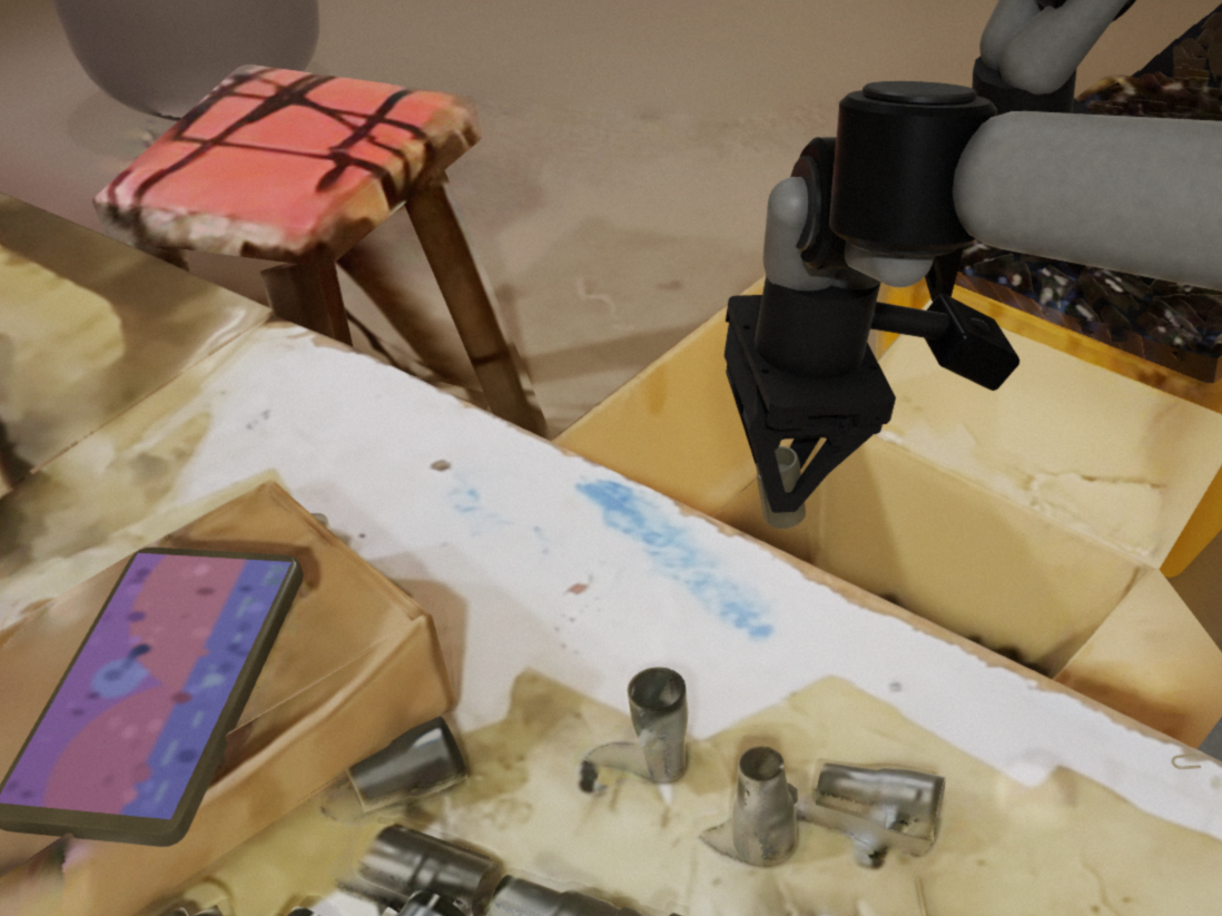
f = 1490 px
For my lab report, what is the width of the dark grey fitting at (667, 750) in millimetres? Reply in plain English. About 21 millimeters across.
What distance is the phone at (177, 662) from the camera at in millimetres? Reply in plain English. Around 581 millimeters.
